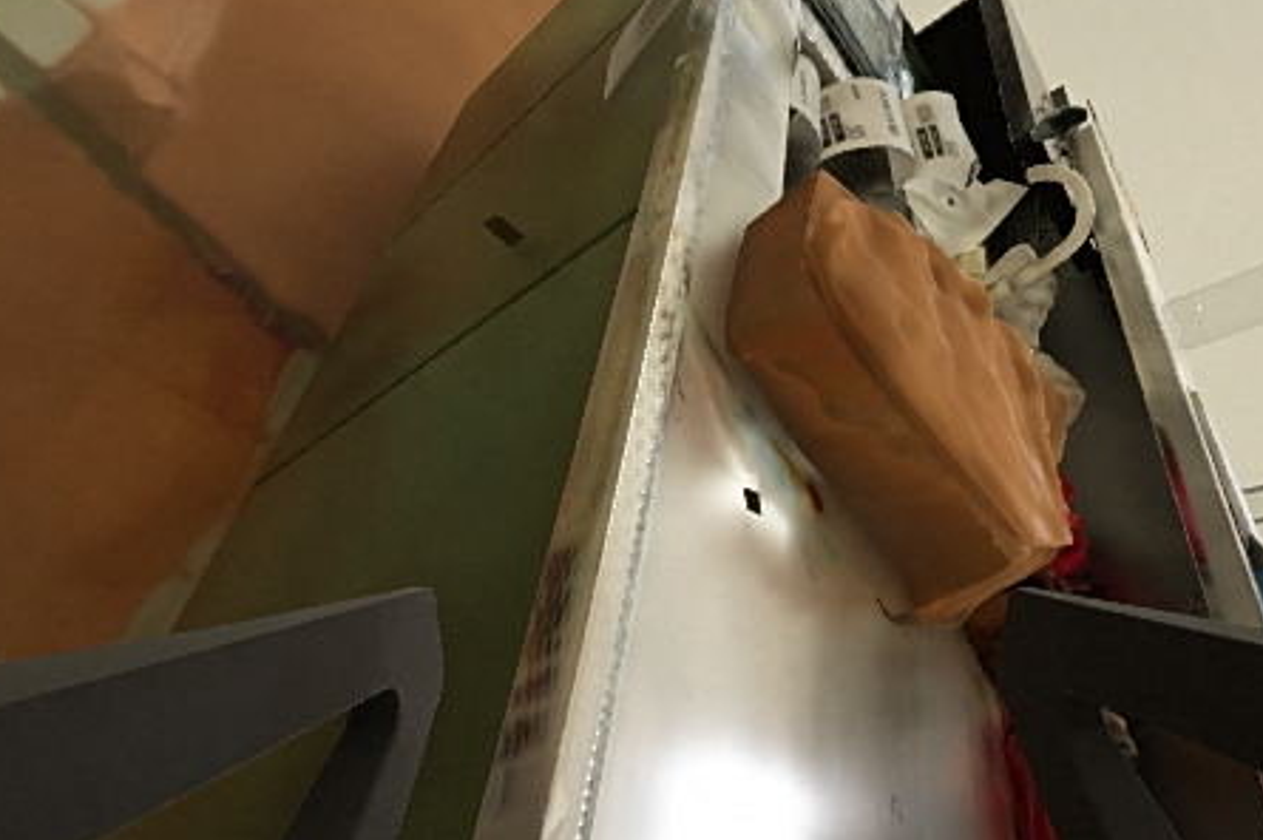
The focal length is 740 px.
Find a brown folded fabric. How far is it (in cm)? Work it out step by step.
Position in the image: (869, 245)
Opposite edges: (837, 199), (1061, 497)
Size in the image = √((1061 - 837)² + (497 - 199)²) = 373 px
Actual size ≈ 30.1 cm
Depth = focal length × actual size / size in the image = 740 × 30.1 / 373 = 59.7 cm
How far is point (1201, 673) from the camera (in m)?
0.061
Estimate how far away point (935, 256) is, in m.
0.608
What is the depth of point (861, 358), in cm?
50.1
